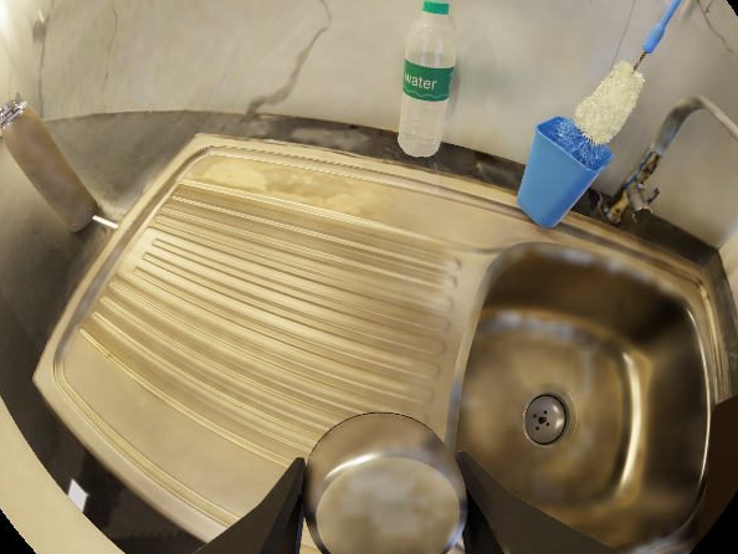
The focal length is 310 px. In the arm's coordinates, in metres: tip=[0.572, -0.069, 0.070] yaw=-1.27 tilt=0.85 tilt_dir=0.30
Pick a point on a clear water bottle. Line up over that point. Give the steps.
Clear water bottle: pixel (426, 123)
Where the gripper would land: (371, 451)
Gap right in the image ≈ 0.070 m
Gap up in the image ≈ 0.337 m
Image right, in the arm's axes = (cos(yaw), sin(yaw)) = (cos(-1.27), sin(-1.27)) = (0.296, -0.955)
Image up, in the arm's axes = (-sin(yaw), cos(yaw)) = (0.955, 0.296)
Move = gap right × image right + gap up × image up = 0.070 × (0.296, -0.955) + 0.337 × (0.955, 0.296) = (0.343, 0.033) m
Target = tip + move = (0.572, -0.069) + (0.343, 0.033) = (0.915, -0.036) m
Distance to move = √(0.343² + 0.033²) = 0.345 m
Lined up before the move (within 0.02 m)? 0.345 ≥ 0.02, so no
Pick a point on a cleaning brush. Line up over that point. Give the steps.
Cleaning brush: pixel (605, 106)
Where the gripper would land: (371, 451)
Gap right in the image ≈ 0.211 m
Gap up in the image ≈ 0.231 m
Image right, in the arm's axes = (cos(yaw), sin(yaw)) = (cos(-1.27), sin(-1.27)) = (0.296, -0.955)
Image up, in the arm's axes = (-sin(yaw), cos(yaw)) = (0.955, 0.296)
Move = gap right × image right + gap up × image up = 0.211 × (0.296, -0.955) + 0.231 × (0.955, 0.296) = (0.283, -0.133) m
Target = tip + move = (0.572, -0.069) + (0.283, -0.133) = (0.855, -0.202) m
Distance to move = √(0.283² + (-0.133)²) = 0.313 m
Lined up before the move (within 0.02 m)? 0.313 ≥ 0.02, so no
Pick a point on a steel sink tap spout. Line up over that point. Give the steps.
Steel sink tap spout: pixel (676, 121)
Where the gripper would land: (371, 451)
Gap right in the image ≈ 0.360 m
Gap up in the image ≈ 0.254 m
Image right, in the arm's axes = (cos(yaw), sin(yaw)) = (cos(-1.27), sin(-1.27)) = (0.296, -0.955)
Image up, in the arm's axes = (-sin(yaw), cos(yaw)) = (0.955, 0.296)
Move = gap right × image right + gap up × image up = 0.360 × (0.296, -0.955) + 0.254 × (0.955, 0.296) = (0.349, -0.269) m
Target = tip + move = (0.572, -0.069) + (0.349, -0.269) = (0.921, -0.338) m
Distance to move = √(0.349² + (-0.269)²) = 0.441 m
Lined up before the move (within 0.02 m)? 0.441 ≥ 0.02, so no
